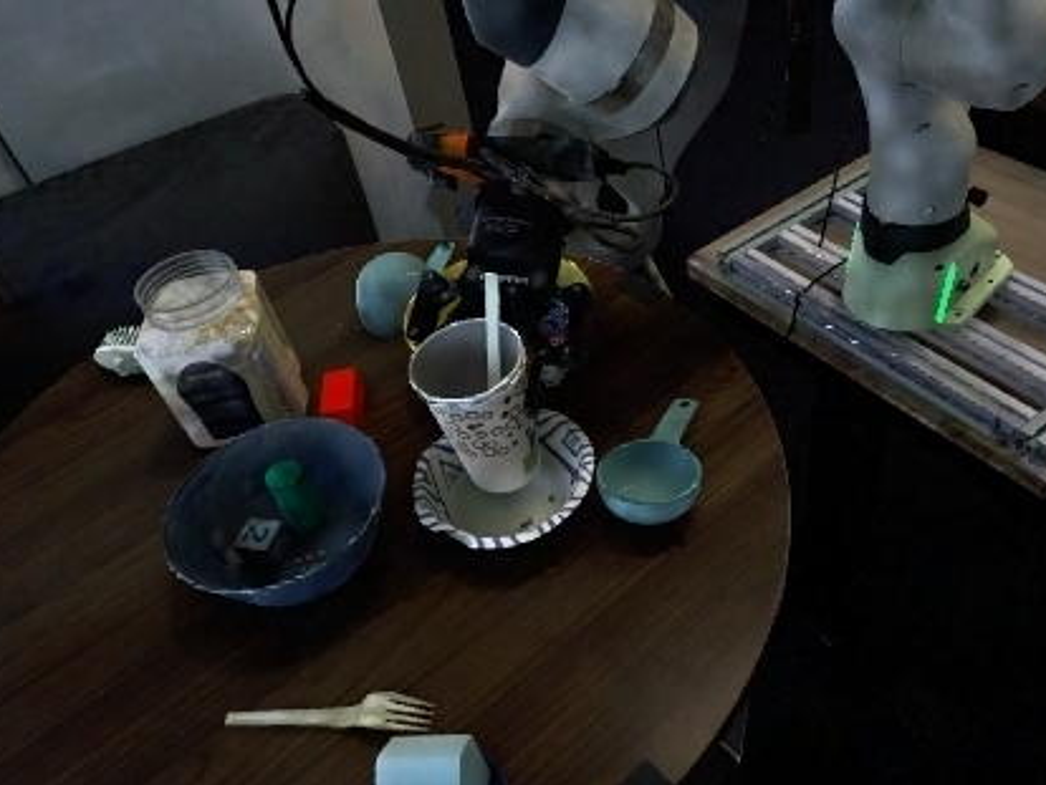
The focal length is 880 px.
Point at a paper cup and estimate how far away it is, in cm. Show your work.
Location: (445, 359)
Endpoints: (409, 381), (522, 343)
Size in pixels = √((522 − 409)² + (381 − 343)²) = 119 px
True size ≈ 8.8 cm
Depth = focal length × true size / size in pixels = 880 × 8.8 / 119 = 65.1 cm
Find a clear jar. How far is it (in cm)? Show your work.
Location: (193, 349)
Endpoints: (152, 379), (275, 318)
Size in pixels = √((275 − 152)² + (379 − 318)²) = 137 px
True size ≈ 12.4 cm
Depth = focal length × true size / size in pixels = 880 × 12.4 / 137 = 79.6 cm
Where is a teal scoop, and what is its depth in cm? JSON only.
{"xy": [648, 483], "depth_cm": 71.9}
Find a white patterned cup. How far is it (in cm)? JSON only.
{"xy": [496, 432], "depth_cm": 64.9}
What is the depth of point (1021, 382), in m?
1.047
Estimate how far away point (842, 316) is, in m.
1.134
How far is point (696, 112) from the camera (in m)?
2.263
